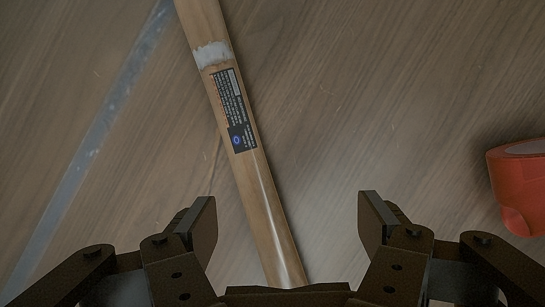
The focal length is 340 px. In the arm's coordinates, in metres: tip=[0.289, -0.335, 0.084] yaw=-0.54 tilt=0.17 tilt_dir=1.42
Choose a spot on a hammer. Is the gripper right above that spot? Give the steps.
Hammer: at (272, 247)
Where the gripper would land: (298, 166)
Error right in the picture ≈ -0.026 m
Error up in the picture ≈ -0.069 m
Picture right, in the arm's axes = (cos(yaw), sin(yaw)) = (cos(-0.54), sin(-0.54)) = (0.858, -0.514)
Picture up, in the arm's axes = (-sin(yaw), cos(yaw)) = (0.514, 0.858)
Move = error right · picture right + error up · picture up = -0.026 · (0.858, -0.514) + (-0.069) · (0.514, 0.858) = (-0.058, -0.046) m
Target = tip + move = (0.289, -0.335) + (-0.058, -0.046) = (0.231, -0.381) m
Length of the move = √((-0.058)² + (-0.046)²) = 0.074 m
Lined up (within 0.02 m)? 0.074 ≥ 0.02, so no
